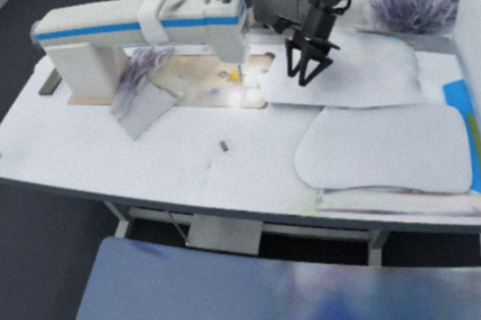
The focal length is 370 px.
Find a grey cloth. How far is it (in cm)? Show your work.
Location: (139, 118)
Endpoints: (122, 126), (164, 88)
Apparent size = √((164 − 122)² + (126 − 88)²) = 57 px
True size ≈ 13.5 cm
Depth = focal length × true size ÷ apparent size = 370 × 13.5 ÷ 57 = 87.6 cm
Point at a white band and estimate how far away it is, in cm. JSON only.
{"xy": [149, 15], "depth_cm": 66.0}
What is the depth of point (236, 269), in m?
0.601
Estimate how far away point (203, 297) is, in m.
0.579
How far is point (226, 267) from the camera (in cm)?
60.6
